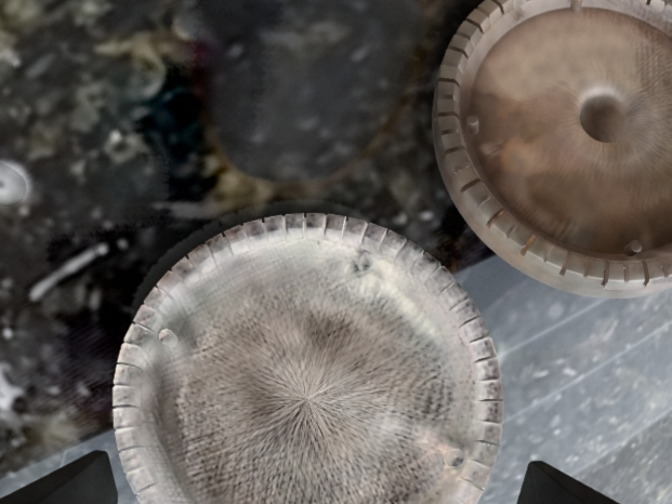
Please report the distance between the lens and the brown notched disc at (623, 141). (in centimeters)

About 11.4 centimeters from the camera.

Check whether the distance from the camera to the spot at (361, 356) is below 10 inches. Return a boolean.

true

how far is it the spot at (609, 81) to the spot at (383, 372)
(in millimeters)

roughly 85 millimeters

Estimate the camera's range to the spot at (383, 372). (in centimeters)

The spot at (383, 372) sits about 11.4 centimeters away.

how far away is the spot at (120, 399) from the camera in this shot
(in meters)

About 0.107 meters.

